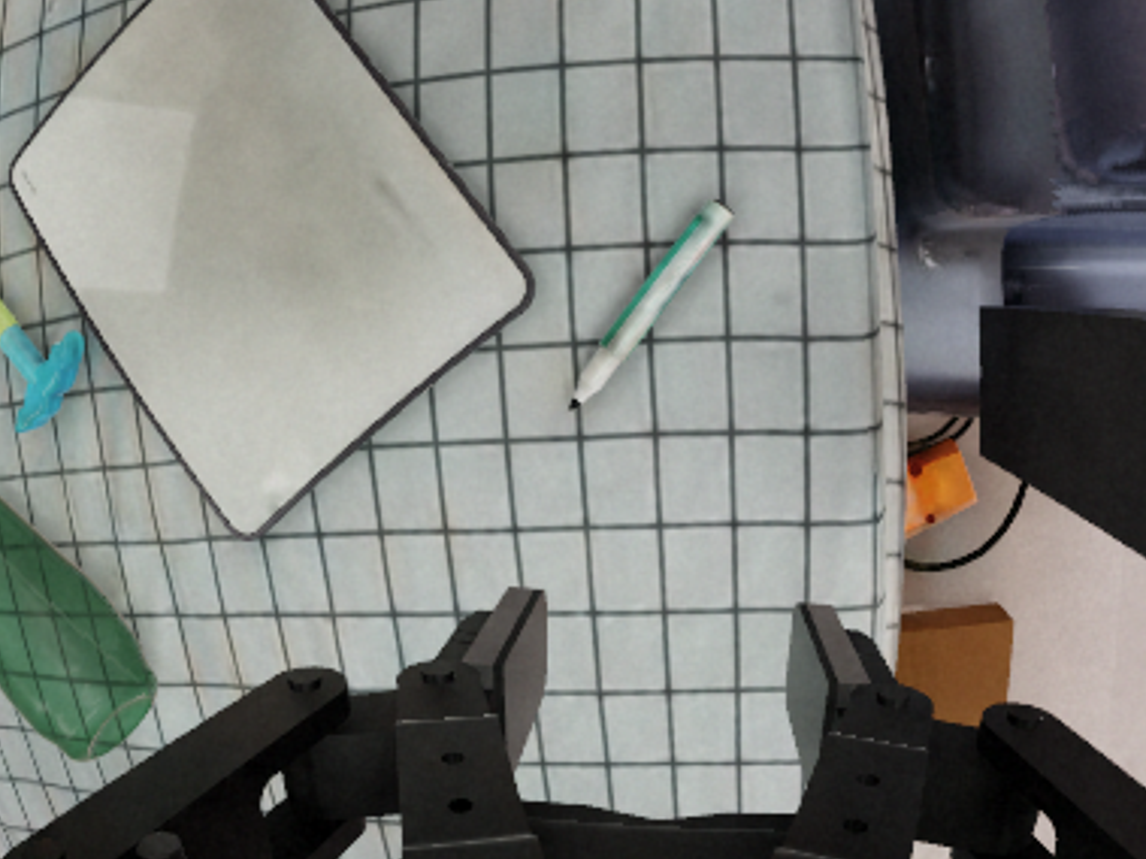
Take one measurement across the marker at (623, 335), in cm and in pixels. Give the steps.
True size: about 12.2 cm
Edges: (568, 409), (722, 205)
Size in the image = sqrt((722 - 568)^2 + (409 - 205)^2) = 256 px
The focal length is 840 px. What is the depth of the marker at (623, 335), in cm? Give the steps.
Depth = focal length * true size / size in the image = 840 * 12.2 / 256 = 40.0 cm
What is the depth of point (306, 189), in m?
0.370
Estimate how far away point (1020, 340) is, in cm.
62.7
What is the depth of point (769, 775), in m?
0.469
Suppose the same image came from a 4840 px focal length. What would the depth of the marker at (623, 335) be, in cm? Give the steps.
Depth = focal length * true size / size in the image = 4840 * 12.2 / 256 = 230.7 cm
